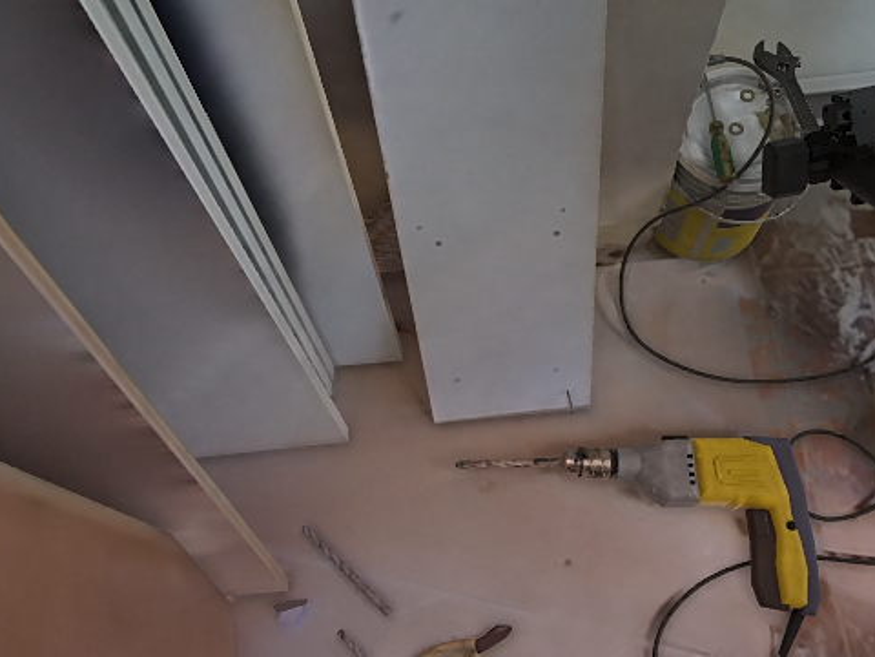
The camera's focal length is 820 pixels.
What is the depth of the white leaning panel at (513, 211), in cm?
86.8
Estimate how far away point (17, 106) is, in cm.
52.3
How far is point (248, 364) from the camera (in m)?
0.89
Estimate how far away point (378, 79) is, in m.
0.75
